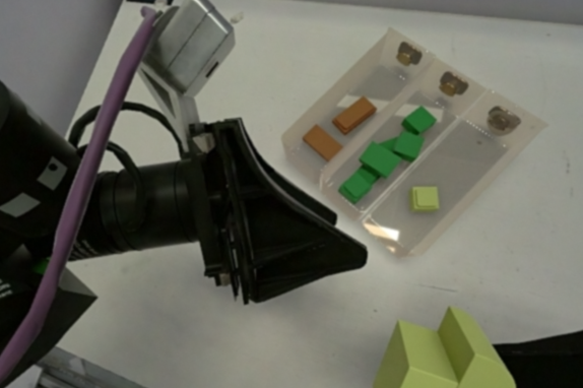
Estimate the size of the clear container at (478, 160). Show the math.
Physical size ≈ 24.5 cm
Edge pixels: (383, 246), (518, 106)
Size in the image = sqrt((518 - 383)^2 + (246 - 106)^2) = 194 px
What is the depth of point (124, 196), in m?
0.17
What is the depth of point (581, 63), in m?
0.41
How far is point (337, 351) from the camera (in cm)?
38.2
